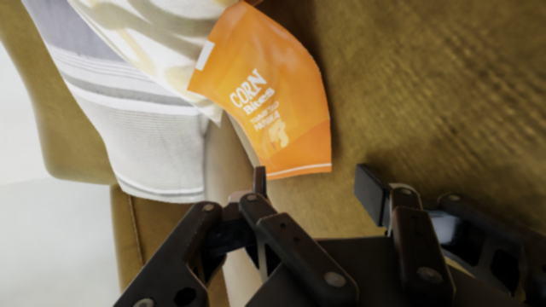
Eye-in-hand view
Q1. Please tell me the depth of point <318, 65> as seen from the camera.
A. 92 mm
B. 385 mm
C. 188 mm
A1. C.

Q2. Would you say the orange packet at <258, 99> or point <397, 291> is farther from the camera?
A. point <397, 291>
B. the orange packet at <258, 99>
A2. B.

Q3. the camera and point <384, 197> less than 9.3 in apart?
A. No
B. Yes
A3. B.

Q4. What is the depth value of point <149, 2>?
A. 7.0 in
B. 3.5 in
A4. A.

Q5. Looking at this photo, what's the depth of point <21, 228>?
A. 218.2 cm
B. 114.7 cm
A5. B.

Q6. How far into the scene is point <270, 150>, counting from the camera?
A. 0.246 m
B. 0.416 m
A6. A.

